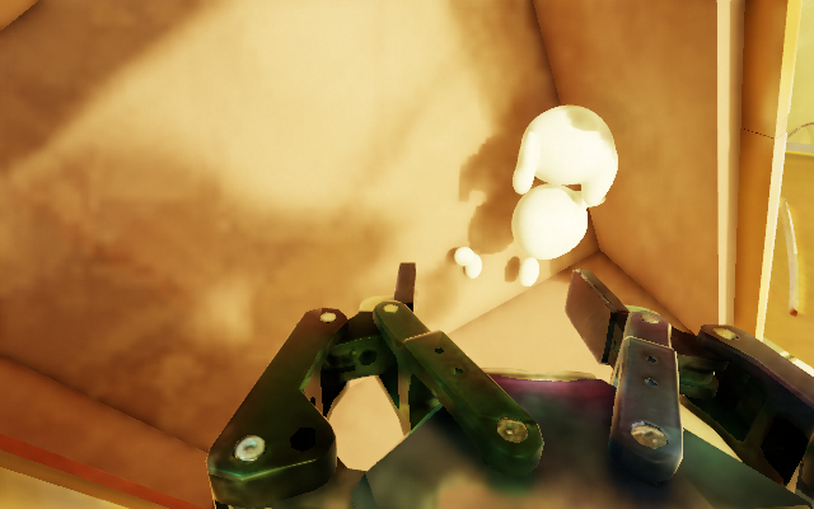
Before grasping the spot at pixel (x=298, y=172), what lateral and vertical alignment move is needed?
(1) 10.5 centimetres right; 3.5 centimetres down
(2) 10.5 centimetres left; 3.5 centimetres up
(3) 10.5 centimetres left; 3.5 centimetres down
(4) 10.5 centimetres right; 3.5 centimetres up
2
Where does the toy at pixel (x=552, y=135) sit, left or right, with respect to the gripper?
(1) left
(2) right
2
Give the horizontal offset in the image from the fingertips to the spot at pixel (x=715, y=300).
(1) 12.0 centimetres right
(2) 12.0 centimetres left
1
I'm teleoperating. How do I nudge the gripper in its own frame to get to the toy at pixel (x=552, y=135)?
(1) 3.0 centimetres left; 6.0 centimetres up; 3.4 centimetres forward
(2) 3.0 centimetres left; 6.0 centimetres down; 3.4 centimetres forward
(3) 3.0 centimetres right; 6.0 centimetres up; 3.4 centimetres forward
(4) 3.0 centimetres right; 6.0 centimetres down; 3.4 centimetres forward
3
